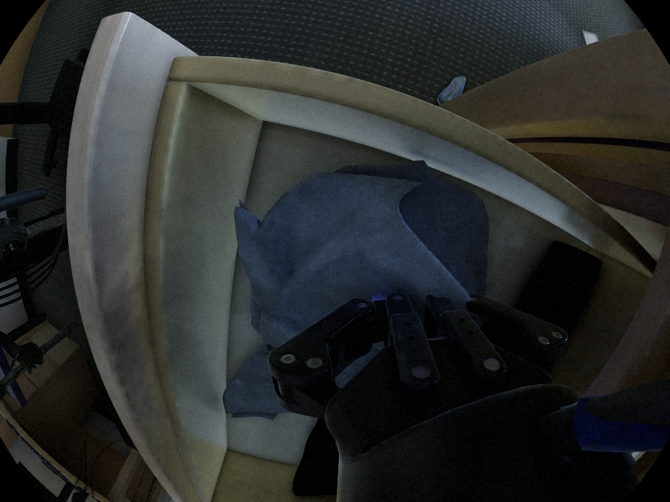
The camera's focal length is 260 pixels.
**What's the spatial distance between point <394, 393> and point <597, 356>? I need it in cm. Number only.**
35.2

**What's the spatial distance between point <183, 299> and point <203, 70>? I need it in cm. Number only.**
13.6

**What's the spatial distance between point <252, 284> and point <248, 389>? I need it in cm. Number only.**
16.1

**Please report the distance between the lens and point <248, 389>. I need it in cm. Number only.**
27.9

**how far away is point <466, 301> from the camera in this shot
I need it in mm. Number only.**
117

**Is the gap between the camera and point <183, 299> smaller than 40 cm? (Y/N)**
Y

